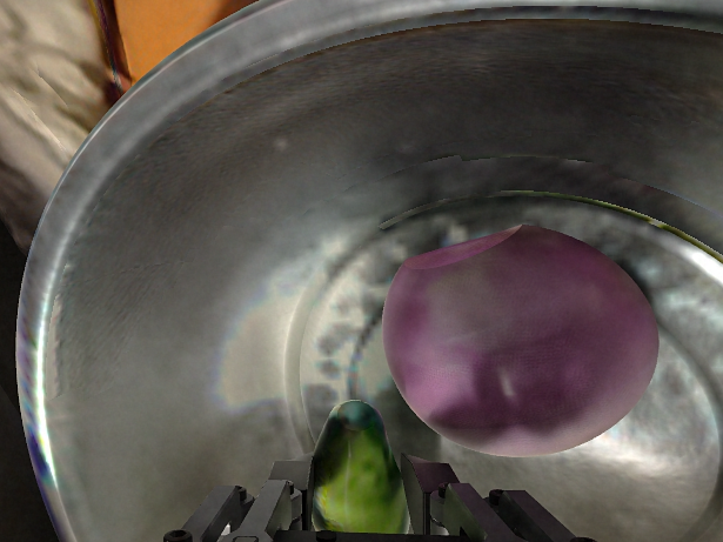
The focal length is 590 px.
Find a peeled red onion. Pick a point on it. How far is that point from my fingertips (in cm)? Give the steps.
Where the fingertips would meet: pixel (357, 460), depth: about 22.8 cm
Peeled red onion: pixel (504, 350), depth: about 18.0 cm
Ahead = object depth - fingertip depth = 18.0 - 22.8 = -4.8 cm
Right of the fingertips: about 4.1 cm
Down from the fingertips: about -4.8 cm
Straight-line distance = sqrt(ahead^2 + right^2 + down^2) = sqrt((-4.8)^2 + 4.1^2 + (-4.8)^2) = 7.9 cm
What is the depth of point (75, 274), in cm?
18.4
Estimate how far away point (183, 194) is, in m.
0.18
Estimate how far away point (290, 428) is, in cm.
28.2
